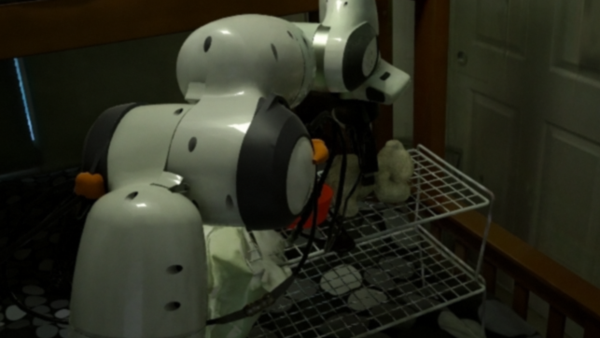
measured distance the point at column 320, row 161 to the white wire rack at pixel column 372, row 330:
65.6 cm
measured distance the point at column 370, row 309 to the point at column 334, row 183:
43.5 cm
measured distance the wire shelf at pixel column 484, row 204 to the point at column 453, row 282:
48.2 cm
